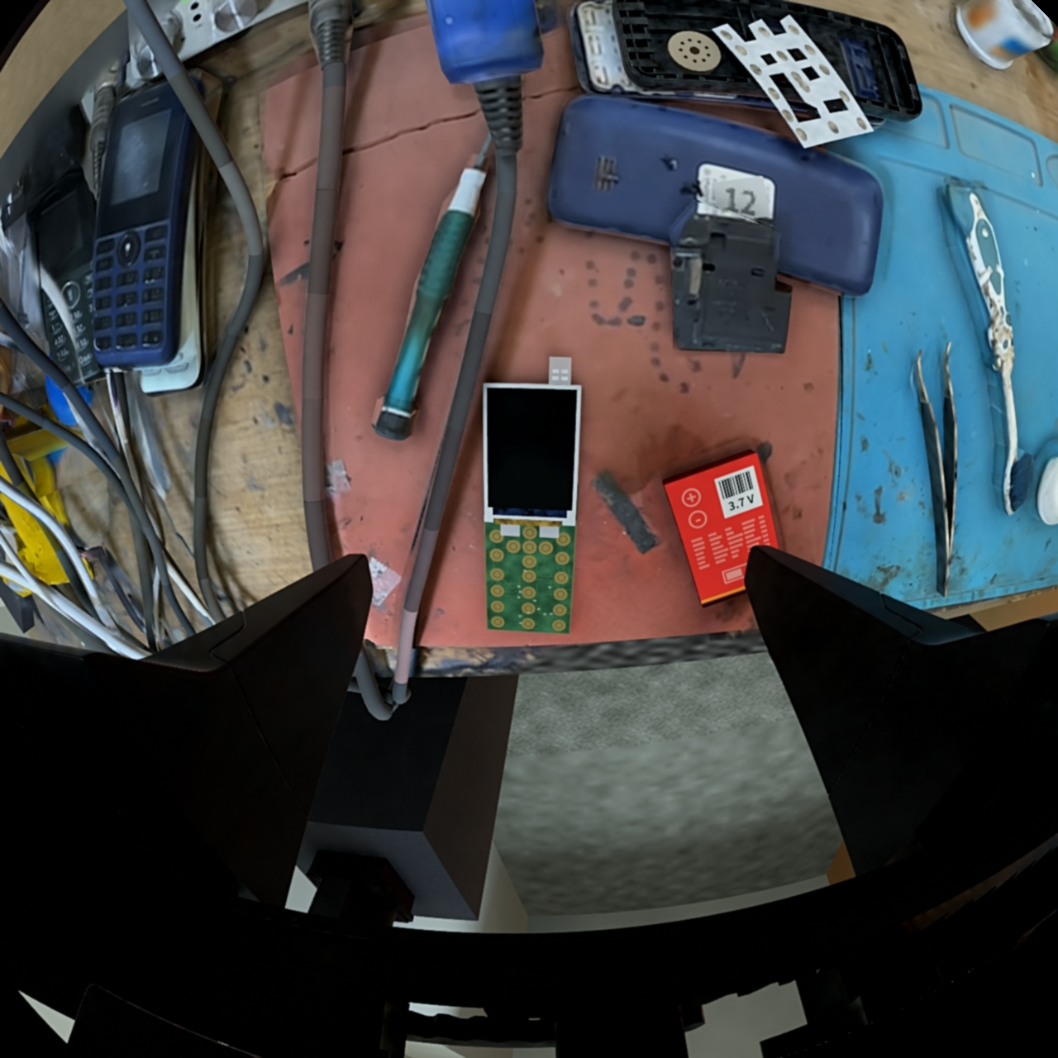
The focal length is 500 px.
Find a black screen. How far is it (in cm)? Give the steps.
Position in the image: (542, 472)
Edges: (531, 383), (531, 519)
Span in pixels = 519 - 383 = 136 px
Actual span: about 4.7 cm
Distance = focal length * actual span / span in pixels = 500 * 4.7 / 136 = 17.3 cm
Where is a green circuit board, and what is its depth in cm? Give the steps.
Position in the image: (536, 579)
Edges: (484, 554), (574, 559)
Span in pixels = sqrt((574 - 484)^2 + (559 - 554)^2) = 90 px
Actual span: about 3.3 cm
Distance = focal length * actual span / span in pixels = 500 * 3.3 / 90 = 18.3 cm
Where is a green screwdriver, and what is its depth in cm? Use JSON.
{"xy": [462, 220], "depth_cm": 13.3}
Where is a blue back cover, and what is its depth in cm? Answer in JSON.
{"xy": [751, 175], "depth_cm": 12.2}
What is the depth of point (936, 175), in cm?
11.3
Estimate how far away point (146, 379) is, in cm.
16.0
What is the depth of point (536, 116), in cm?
12.6
